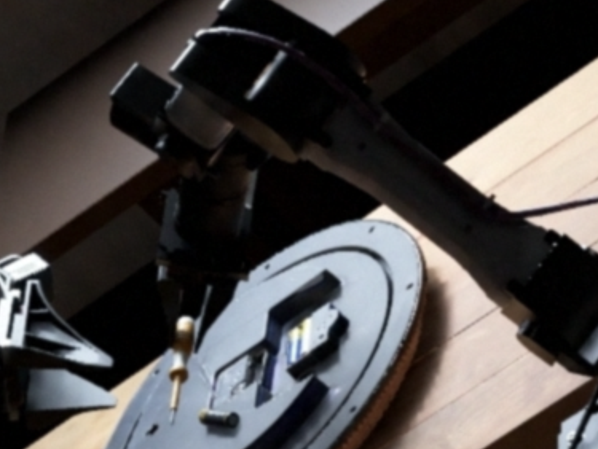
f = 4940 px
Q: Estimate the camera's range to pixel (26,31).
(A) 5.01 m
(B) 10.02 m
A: A
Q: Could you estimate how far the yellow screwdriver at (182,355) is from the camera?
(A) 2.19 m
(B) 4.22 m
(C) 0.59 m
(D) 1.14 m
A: B
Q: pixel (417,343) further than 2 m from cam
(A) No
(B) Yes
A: B
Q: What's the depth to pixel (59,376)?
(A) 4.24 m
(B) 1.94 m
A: A
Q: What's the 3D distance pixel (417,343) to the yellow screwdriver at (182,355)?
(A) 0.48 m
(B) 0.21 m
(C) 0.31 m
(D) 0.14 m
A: B
